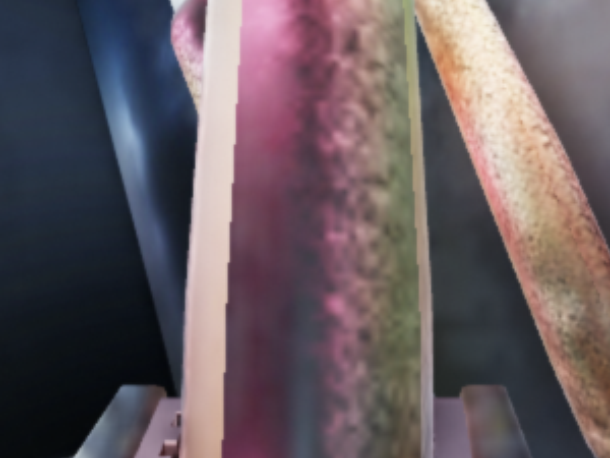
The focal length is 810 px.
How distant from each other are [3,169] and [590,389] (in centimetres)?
15.4

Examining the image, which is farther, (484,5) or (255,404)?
(484,5)

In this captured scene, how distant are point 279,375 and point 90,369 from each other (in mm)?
154

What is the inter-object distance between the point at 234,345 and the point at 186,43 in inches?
5.13

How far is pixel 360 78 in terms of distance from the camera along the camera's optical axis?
0.066 m

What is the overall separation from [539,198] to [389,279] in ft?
0.239

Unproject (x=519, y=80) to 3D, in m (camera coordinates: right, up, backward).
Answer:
(0.037, 0.026, -0.135)

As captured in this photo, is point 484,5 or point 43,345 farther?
point 43,345

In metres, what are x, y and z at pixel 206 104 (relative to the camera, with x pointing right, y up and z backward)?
(-0.009, 0.011, -0.073)

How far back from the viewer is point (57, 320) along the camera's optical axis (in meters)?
0.205

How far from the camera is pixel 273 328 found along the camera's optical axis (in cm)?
6.2

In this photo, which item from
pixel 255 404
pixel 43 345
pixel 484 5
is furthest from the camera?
pixel 43 345

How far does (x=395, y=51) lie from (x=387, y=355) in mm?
26

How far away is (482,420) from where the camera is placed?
70 millimetres

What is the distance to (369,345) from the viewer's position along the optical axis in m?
0.062

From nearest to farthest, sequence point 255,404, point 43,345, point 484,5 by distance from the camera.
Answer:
1. point 255,404
2. point 484,5
3. point 43,345

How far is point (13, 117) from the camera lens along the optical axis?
21.9 cm

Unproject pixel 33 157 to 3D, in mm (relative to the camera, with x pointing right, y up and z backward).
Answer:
(-71, 19, -218)

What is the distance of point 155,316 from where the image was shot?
0.734 ft

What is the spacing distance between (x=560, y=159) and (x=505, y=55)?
2.1cm

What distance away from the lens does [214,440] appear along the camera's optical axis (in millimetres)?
65

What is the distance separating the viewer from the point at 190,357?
0.230 feet
